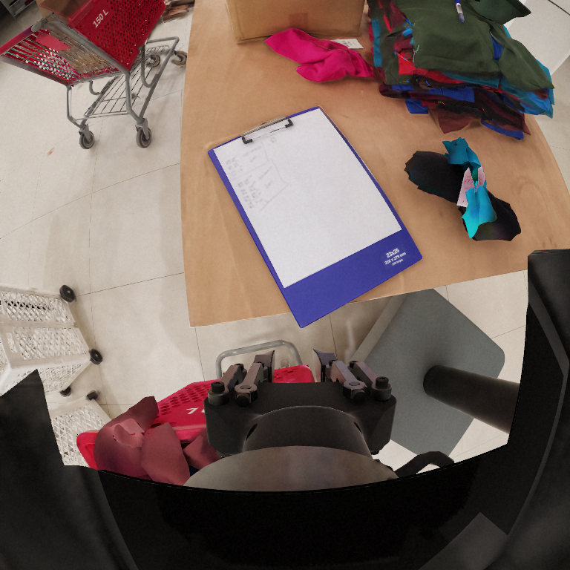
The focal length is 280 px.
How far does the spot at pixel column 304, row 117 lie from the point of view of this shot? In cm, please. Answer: Approximately 45.8 cm.
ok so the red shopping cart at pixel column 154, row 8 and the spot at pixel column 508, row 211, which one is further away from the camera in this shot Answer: The red shopping cart at pixel column 154, row 8, by depth.
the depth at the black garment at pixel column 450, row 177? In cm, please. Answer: Somewhere near 37.7 cm.
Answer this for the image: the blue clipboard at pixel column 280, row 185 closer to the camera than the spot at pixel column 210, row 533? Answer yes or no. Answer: no
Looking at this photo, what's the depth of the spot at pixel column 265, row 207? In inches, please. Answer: Its depth is about 17.1 in.
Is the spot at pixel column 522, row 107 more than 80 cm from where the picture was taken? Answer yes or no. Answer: no
